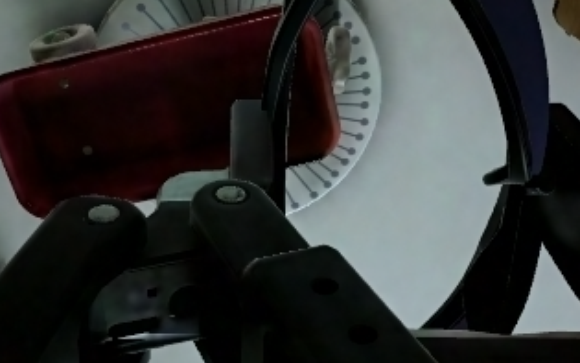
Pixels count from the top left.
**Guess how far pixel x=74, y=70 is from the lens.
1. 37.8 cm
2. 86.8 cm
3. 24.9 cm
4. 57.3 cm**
3

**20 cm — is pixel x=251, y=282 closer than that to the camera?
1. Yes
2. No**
1

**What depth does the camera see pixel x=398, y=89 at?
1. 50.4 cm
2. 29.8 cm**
2

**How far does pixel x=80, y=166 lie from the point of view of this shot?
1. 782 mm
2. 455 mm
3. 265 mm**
3

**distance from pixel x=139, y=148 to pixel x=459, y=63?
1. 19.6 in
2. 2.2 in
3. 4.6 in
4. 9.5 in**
3

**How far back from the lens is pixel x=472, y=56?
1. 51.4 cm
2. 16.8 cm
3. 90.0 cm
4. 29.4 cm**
4

